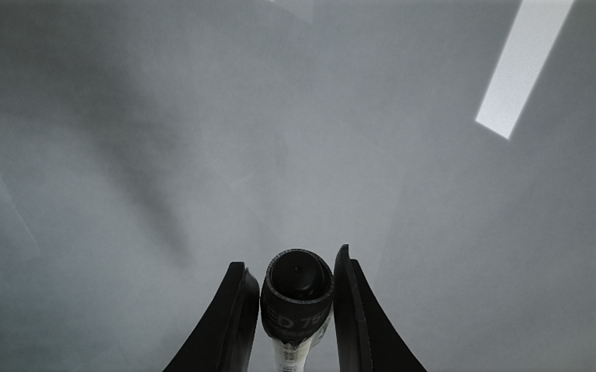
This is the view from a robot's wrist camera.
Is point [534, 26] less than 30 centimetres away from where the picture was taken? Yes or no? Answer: Yes.
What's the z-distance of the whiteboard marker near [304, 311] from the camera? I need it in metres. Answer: About 0.115 metres.
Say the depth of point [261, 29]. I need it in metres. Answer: About 0.159 metres.
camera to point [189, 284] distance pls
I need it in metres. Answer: About 0.262 metres.
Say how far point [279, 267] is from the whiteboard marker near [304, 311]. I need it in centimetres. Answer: About 1.3 centimetres.
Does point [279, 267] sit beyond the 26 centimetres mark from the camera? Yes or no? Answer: No.
